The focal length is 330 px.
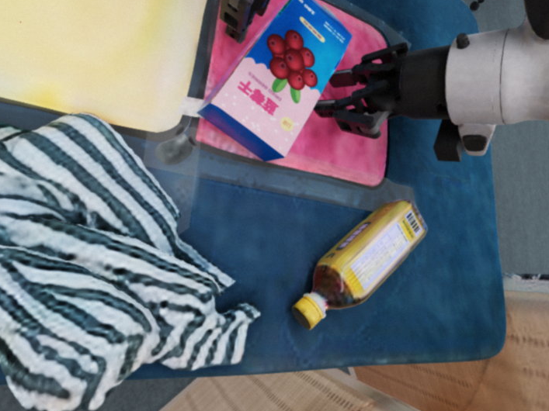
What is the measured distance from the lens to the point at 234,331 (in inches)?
13.90

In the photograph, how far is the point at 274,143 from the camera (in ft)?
1.193

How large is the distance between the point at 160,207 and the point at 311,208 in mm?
186

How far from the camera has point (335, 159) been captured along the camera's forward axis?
45.4 cm

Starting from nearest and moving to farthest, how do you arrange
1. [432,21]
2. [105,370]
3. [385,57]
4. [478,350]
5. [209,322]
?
[105,370], [209,322], [385,57], [478,350], [432,21]

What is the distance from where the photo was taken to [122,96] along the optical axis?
35.6 cm

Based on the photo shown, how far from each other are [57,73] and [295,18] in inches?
10.40

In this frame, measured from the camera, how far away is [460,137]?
337 mm

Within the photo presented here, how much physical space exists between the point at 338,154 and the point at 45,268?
0.338 m

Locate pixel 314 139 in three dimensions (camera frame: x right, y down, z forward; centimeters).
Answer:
(5.9, -9.2, 44.3)

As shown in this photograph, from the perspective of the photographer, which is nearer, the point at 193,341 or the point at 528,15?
the point at 528,15

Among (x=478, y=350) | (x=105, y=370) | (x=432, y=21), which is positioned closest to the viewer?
(x=105, y=370)

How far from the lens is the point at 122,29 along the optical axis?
1.190 ft

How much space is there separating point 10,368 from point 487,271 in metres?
0.636

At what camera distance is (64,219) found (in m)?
0.311

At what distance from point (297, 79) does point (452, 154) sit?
20.1cm

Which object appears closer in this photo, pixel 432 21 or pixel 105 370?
pixel 105 370

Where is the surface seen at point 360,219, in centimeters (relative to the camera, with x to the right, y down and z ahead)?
(12.7, 1.8, 46.4)

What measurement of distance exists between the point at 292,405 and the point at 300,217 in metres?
0.432

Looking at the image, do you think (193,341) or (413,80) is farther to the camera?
(193,341)

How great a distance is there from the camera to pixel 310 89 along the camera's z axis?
39.3 cm

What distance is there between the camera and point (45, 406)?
26.7cm

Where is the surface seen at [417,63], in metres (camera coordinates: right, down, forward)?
(0.144, -0.143, 0.303)
